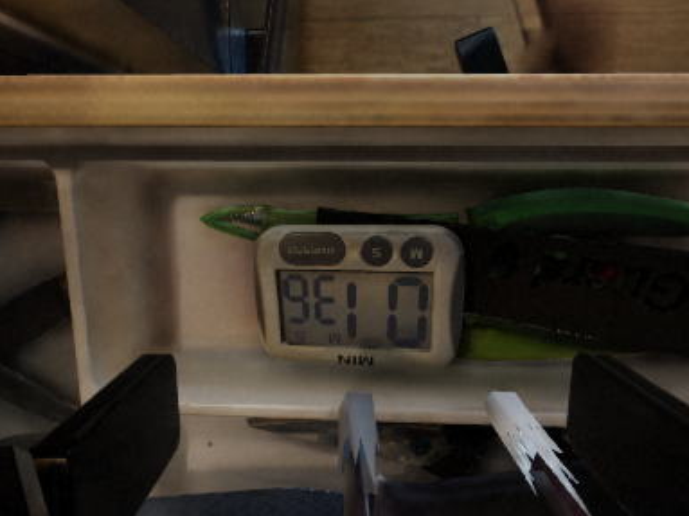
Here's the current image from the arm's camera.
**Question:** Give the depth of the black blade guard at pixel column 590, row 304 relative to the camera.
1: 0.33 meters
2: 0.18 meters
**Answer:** 2

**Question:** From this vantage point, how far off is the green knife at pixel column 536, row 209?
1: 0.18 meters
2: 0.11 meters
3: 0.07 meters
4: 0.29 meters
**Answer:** 1

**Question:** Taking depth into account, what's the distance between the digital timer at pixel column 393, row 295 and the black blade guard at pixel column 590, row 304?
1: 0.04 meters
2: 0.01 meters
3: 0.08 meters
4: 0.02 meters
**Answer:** 3

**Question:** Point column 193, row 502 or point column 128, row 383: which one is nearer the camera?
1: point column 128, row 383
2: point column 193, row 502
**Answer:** 1

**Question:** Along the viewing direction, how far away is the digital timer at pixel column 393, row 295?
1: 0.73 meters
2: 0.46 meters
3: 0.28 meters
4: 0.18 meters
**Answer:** 4

